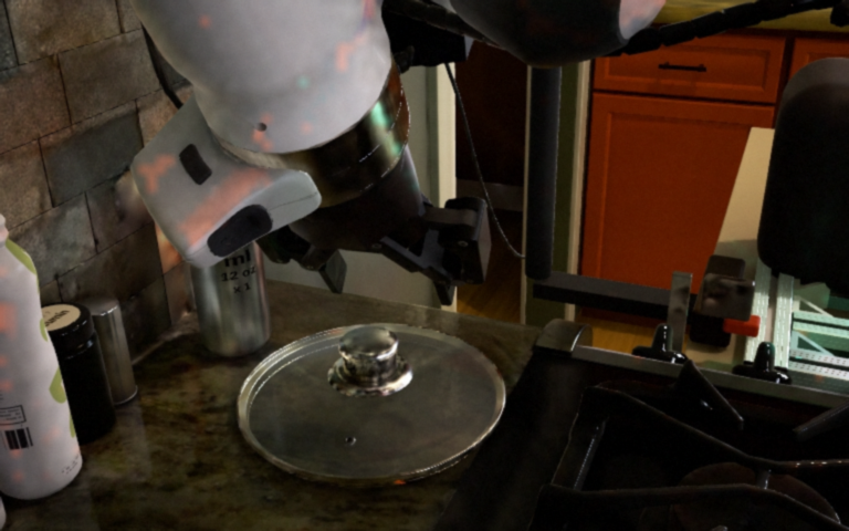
So how long's the glass pot lid located at (442, 415)?
Answer:
Best guess, 189 millimetres.
Distance from the glass pot lid located at (442, 415) to the grate located at (684, 396)?
Answer:
It comes to 161 millimetres.
